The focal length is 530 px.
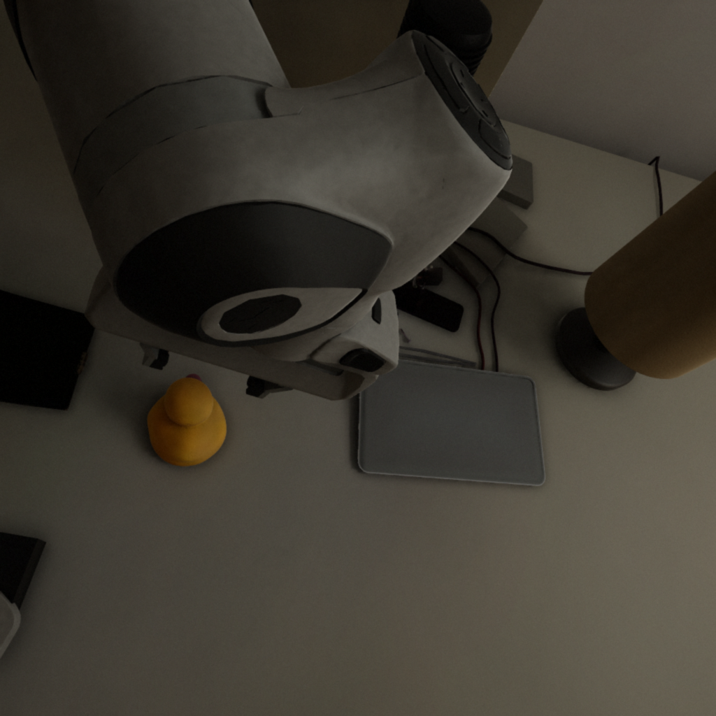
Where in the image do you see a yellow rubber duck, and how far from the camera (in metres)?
[194,433], 0.469 metres

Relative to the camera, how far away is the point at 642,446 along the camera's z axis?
63.0 cm

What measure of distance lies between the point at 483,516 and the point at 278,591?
21.7 centimetres

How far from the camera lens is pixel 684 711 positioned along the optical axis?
0.511 metres

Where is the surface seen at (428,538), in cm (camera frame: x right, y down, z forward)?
(6.9, 17.6, 51.5)

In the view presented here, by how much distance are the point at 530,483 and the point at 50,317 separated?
51.0cm

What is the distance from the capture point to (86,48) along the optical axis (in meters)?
0.179

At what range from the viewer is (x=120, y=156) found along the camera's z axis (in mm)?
171

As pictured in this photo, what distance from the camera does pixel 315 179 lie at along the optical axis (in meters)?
0.182

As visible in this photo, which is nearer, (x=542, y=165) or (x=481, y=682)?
(x=481, y=682)

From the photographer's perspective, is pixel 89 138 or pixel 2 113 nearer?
pixel 89 138

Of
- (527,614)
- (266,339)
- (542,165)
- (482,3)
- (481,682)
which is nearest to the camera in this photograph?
(266,339)

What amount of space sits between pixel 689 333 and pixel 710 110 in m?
0.566

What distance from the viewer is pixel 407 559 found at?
502mm

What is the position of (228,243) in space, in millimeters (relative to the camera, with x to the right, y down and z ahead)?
(-41, -37, 170)

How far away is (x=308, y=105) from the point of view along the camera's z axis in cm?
18.6

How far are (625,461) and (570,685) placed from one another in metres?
0.249

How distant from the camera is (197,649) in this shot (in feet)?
1.402
